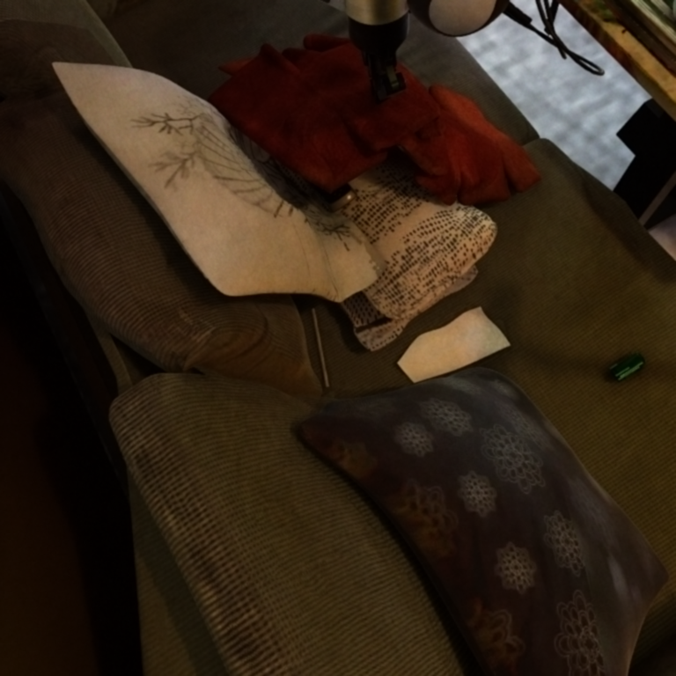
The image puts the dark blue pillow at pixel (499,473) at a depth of 81.1 centimeters.
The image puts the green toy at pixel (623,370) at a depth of 107.7 centimeters.
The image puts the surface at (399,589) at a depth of 74.3 centimeters.
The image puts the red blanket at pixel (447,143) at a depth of 106.8 centimeters.
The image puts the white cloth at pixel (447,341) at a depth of 116.1 centimeters.
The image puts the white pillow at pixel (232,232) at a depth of 80.5 centimeters.
